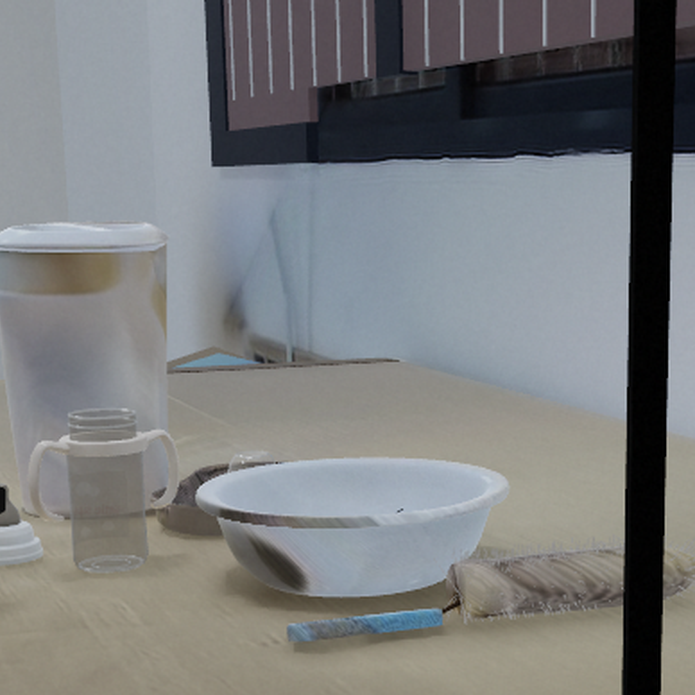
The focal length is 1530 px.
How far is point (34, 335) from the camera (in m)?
1.133
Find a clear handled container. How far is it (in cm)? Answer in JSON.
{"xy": [92, 463], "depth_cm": 98.6}
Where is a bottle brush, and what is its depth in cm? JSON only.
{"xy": [575, 575], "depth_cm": 89.7}
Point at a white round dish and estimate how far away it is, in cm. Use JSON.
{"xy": [314, 522], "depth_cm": 90.0}
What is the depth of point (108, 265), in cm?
112.7
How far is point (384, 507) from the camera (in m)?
1.076
